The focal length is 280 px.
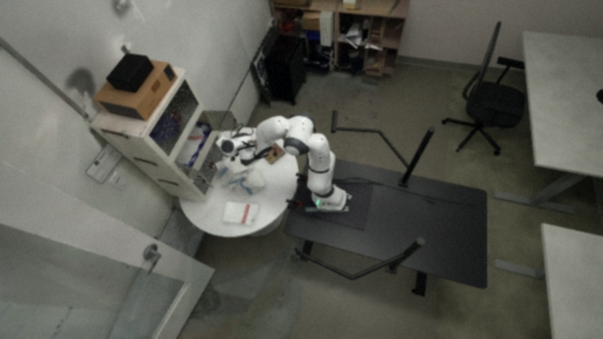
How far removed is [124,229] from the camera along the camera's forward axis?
4.643ft

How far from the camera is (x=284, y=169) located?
7.001 feet

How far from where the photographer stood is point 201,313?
7.800ft

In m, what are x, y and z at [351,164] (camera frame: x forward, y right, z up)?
(2.006, 0.356, 0.037)

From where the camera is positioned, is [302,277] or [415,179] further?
[302,277]

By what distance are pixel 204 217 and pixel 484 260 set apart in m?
1.784

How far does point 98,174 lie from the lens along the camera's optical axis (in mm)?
1534

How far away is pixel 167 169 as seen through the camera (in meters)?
1.631

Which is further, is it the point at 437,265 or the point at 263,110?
the point at 263,110

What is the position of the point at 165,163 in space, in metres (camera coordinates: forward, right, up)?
(1.562, -0.749, 0.034)

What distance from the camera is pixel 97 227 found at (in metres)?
1.268

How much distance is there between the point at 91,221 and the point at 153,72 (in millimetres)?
747

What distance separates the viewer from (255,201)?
2029 mm

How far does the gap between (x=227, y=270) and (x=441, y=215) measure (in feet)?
5.960

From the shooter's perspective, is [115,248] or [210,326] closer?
[115,248]

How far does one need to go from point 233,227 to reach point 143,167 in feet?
2.224

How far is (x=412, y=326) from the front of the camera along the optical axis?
87.06 inches
